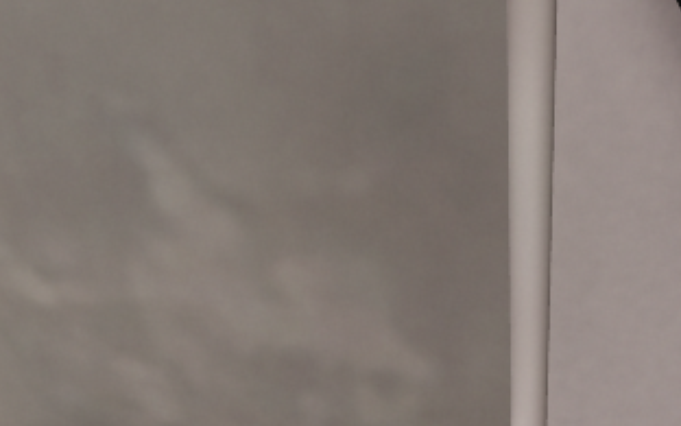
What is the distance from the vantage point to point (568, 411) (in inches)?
2.58

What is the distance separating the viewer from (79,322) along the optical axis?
0.238 ft

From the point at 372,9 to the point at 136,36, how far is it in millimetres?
17

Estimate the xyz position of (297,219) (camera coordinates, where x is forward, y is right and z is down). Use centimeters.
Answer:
(6.3, -0.4, 0.1)

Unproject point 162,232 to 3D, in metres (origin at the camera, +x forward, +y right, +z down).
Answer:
(0.065, -0.015, 0.002)

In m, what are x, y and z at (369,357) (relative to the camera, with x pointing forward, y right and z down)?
(0.069, 0.002, 0.013)

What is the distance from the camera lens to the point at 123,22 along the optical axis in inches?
2.23

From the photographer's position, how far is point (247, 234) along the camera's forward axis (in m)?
0.064

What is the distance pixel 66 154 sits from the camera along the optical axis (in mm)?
63

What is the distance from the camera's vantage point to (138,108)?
60mm

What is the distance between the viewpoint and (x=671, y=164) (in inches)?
2.13

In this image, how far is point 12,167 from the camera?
0.064 meters

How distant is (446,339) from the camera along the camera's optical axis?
0.066m
